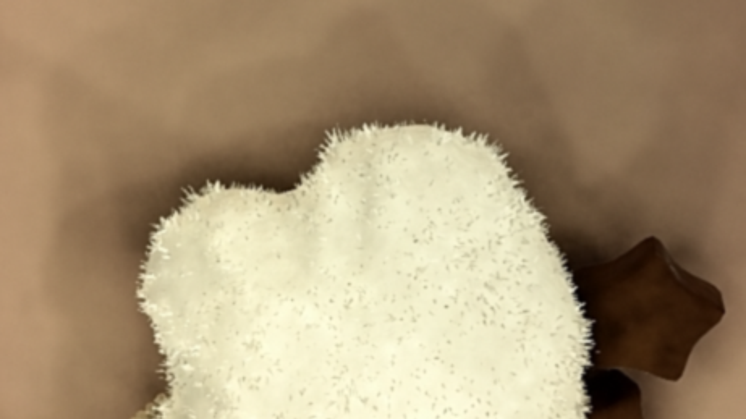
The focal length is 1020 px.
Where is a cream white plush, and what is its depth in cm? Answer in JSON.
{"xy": [295, 338], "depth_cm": 14.4}
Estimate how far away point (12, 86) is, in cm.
16.9
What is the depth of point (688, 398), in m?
0.184
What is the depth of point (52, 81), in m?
0.168
